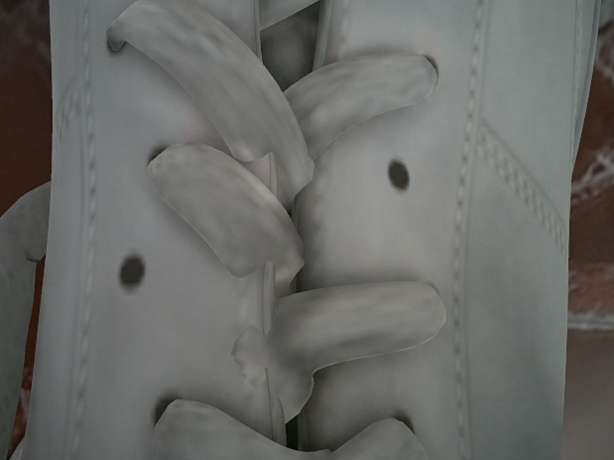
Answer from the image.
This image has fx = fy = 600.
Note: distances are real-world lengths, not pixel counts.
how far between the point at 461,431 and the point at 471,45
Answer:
About 47 mm
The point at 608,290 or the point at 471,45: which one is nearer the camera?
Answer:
The point at 471,45
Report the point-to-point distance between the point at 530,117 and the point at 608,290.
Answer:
About 80 mm
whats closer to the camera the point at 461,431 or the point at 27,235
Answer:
The point at 461,431
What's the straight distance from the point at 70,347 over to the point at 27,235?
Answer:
About 31 mm
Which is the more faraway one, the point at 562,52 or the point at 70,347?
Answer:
The point at 562,52
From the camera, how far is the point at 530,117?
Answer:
About 86 mm
